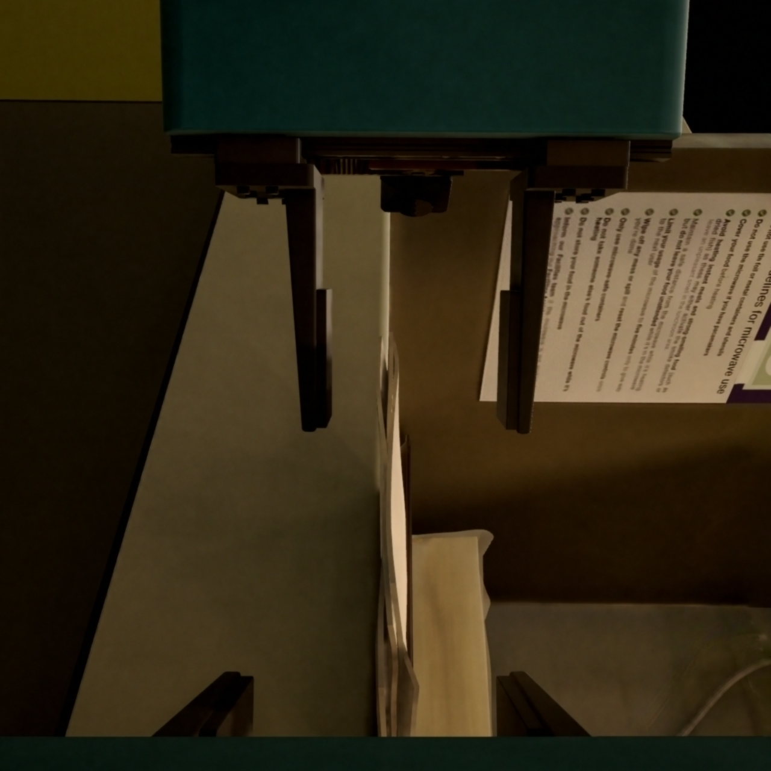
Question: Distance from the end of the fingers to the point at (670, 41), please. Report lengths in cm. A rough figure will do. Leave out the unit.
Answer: 19

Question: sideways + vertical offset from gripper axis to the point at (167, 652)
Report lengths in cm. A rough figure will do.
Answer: 7 to the left; 0 up

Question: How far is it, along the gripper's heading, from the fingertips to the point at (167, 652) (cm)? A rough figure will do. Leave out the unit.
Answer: 7

